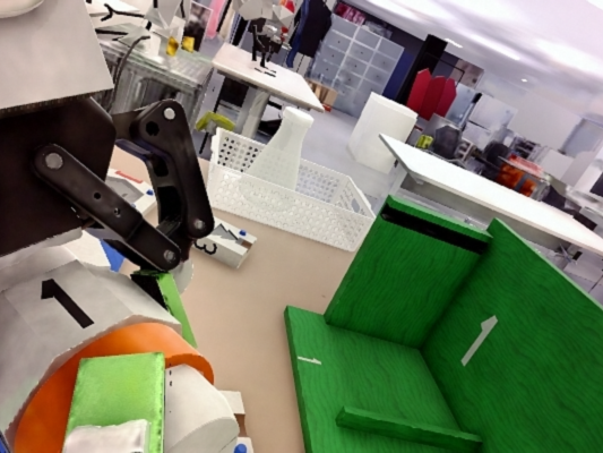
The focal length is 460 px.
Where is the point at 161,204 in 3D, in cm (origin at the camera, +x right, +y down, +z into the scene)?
(-6.4, -1.0, 20.8)

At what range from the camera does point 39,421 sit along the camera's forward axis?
0.441ft

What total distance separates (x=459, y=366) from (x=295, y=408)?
0.646ft

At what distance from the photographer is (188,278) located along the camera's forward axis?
0.199 m

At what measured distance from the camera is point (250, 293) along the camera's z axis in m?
0.556

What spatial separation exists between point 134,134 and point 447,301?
461 millimetres

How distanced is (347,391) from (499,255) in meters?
0.219

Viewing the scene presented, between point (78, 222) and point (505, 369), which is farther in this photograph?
point (505, 369)

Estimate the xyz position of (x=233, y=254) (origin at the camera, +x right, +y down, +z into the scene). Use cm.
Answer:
(-8.7, 3.6, 58.5)

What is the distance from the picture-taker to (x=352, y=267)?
0.523 metres

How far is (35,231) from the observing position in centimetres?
15.3

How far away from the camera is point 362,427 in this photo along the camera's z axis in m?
0.411

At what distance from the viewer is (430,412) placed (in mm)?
479

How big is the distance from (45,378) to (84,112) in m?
0.091

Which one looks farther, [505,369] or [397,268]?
[397,268]

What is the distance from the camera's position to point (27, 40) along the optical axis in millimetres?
114

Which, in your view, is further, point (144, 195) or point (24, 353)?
point (144, 195)
